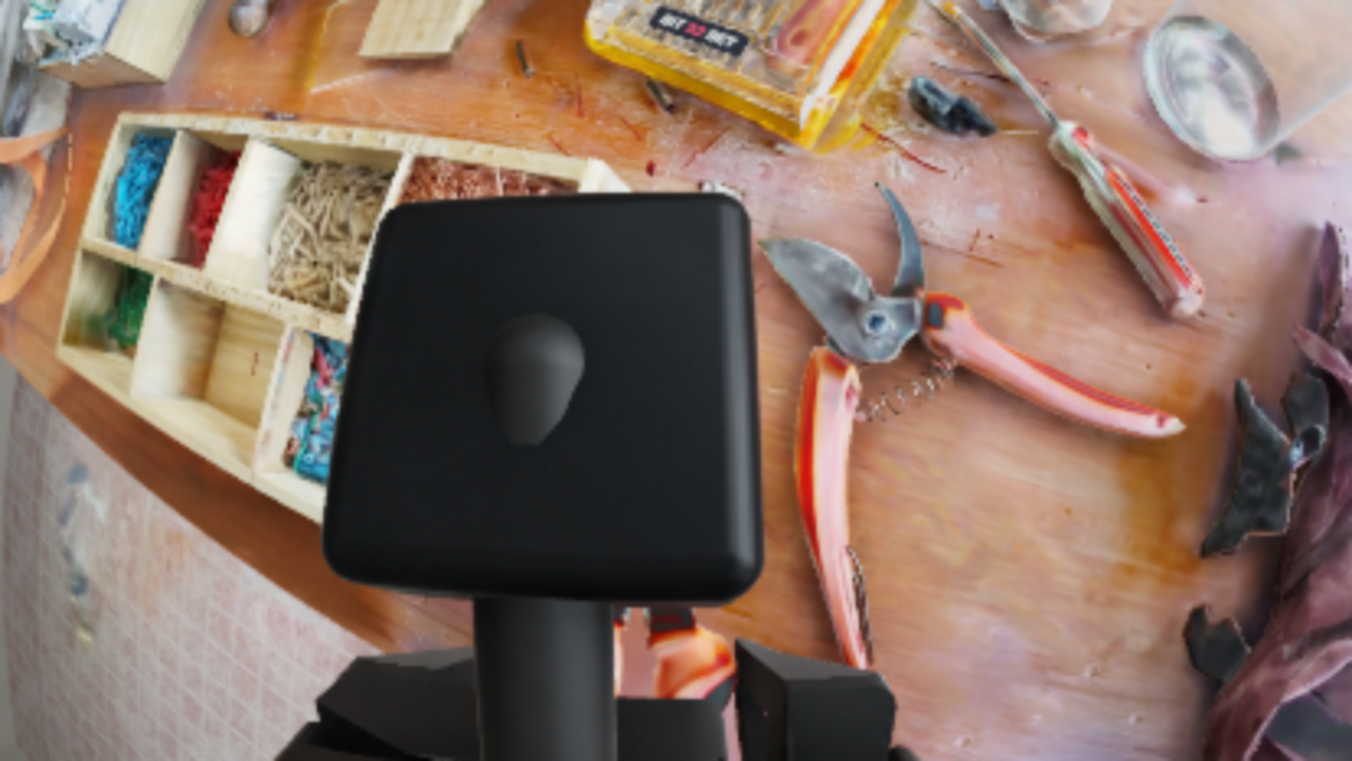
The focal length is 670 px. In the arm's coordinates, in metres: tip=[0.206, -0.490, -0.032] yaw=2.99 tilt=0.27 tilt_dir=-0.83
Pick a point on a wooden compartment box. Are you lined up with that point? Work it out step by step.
Wooden compartment box: at (191, 393)
Spot straight below the gripper: (677, 612)
Error right in the image ≈ -0.237 m
Error up in the image ≈ 0.079 m
Image right, in the arm's axes = (cos(yaw), sin(yaw)) = (cos(2.99), sin(2.99)) = (-0.989, 0.151)
Image up, in the arm's axes = (-sin(yaw), cos(yaw)) = (-0.151, -0.989)
Move = error right × image right + error up × image up = -0.237 × (-0.989, 0.151) + 0.079 × (-0.151, -0.989) = (0.222, -0.114) m
Target = tip + move = (0.206, -0.490) + (0.222, -0.114) = (0.428, -0.604) m
Length of the move = √(0.222² + (-0.114)²) = 0.250 m
Lined up (within 0.02 m)? 0.250 ≥ 0.02, so no
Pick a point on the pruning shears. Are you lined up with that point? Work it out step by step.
Pruning shears: at (814, 279)
Spot straight below the gripper: (677, 612)
Error right in the image ≈ 0.049 m
Error up in the image ≈ 0.115 m
Image right, in the arm's axes = (cos(yaw), sin(yaw)) = (cos(2.99), sin(2.99)) = (-0.989, 0.151)
Image up, in the arm's axes = (-sin(yaw), cos(yaw)) = (-0.151, -0.989)
Move = error right × image right + error up × image up = 0.049 × (-0.989, 0.151) + 0.115 × (-0.151, -0.989) = (-0.066, -0.106) m
Target = tip + move = (0.206, -0.490) + (-0.066, -0.106) = (0.140, -0.596) m
Length of the move = √((-0.066)² + (-0.106)²) = 0.125 m
Lined up (within 0.02 m)? 0.125 ≥ 0.02, so no
